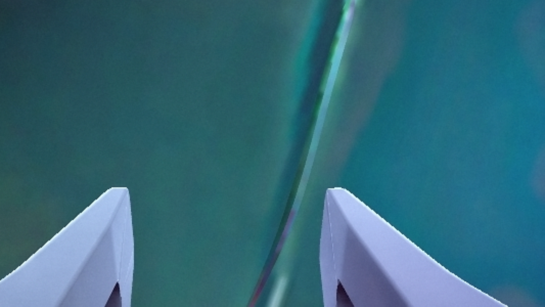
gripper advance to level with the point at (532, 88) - 66 mm
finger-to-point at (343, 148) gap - 69 mm
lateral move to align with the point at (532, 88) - right 78 mm
